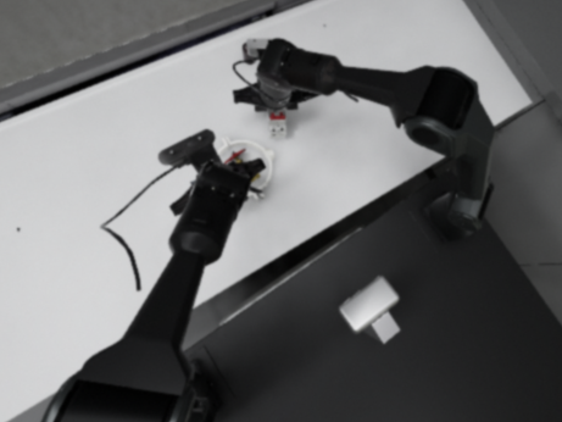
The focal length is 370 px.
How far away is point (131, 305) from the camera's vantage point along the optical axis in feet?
2.513

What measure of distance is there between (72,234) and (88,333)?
18.3cm

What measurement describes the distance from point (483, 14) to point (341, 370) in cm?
92.9

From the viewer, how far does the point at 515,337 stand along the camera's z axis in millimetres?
753

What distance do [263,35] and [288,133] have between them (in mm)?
247

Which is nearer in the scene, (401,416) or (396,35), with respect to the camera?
(401,416)

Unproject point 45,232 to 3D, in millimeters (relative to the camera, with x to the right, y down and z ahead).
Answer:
(-422, 32, 782)

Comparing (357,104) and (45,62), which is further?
(357,104)

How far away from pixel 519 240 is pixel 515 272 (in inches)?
20.91

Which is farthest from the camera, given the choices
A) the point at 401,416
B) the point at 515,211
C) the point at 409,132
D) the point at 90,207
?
the point at 515,211

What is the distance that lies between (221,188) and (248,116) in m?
0.423

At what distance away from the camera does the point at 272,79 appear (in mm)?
546

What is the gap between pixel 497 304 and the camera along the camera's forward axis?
0.763 metres

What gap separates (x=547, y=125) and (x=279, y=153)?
27.72 inches

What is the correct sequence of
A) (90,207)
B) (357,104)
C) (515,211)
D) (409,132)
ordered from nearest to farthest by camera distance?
(409,132) < (90,207) < (357,104) < (515,211)

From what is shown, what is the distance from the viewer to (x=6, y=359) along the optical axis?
749 mm

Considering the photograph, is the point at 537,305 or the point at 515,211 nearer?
the point at 537,305

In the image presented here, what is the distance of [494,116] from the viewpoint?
85.0cm

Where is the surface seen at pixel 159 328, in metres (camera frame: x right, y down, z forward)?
(-0.099, 0.098, 0.352)

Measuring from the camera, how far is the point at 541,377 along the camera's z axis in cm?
74.0

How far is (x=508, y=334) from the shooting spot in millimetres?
753

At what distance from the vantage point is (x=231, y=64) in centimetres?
84.5

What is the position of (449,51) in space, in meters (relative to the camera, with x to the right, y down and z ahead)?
(0.439, -0.417, 0.872)
